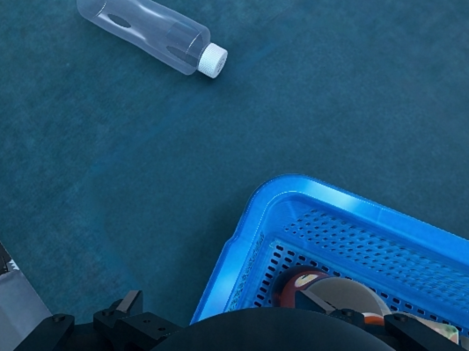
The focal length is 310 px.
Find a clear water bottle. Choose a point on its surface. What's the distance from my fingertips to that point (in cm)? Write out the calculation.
Where the fingertips would meet: at (218, 305), depth ≈ 17.8 cm
Clear water bottle: at (138, 22), depth ≈ 32.3 cm
Forward = object depth − fingertip depth = 32.3 − 17.8 = 14.5 cm
Right of the fingertips ≈ -7.1 cm
Down from the fingertips ≈ -23.5 cm
Total distance = √(forward² + right² + down²) = √(14.5² + (-7.1)² + (-23.5)²) = 28.5 cm
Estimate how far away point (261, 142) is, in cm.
34.1
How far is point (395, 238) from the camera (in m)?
0.221
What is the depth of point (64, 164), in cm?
34.8
